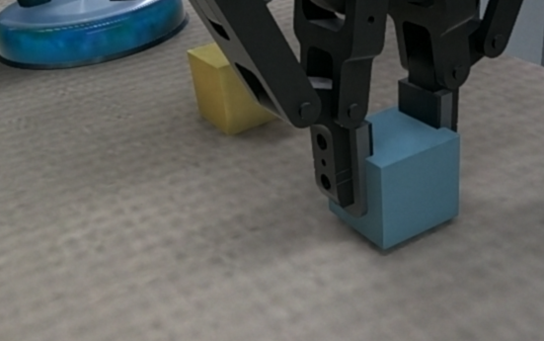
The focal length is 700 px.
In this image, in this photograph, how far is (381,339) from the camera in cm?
21.5

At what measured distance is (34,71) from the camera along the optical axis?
0.47 m

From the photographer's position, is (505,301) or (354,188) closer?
(505,301)

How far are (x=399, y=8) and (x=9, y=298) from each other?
176 millimetres

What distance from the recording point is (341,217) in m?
0.27

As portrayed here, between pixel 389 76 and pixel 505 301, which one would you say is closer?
pixel 505 301

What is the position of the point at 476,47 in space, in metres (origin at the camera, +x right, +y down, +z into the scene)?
(0.073, -0.043, 0.251)

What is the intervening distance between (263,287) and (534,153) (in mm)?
138

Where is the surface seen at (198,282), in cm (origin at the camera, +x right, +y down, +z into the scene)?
(-2.7, 4.1, 25.2)

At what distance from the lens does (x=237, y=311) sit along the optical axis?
23.5 centimetres

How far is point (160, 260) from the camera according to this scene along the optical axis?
0.27 metres

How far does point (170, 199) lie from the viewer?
30.6cm

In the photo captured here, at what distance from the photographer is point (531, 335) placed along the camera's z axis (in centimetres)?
20.9

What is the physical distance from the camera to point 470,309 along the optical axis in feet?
0.73

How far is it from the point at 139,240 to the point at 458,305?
0.13 metres

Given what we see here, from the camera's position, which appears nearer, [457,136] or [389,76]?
[457,136]

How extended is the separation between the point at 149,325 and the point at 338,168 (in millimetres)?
84
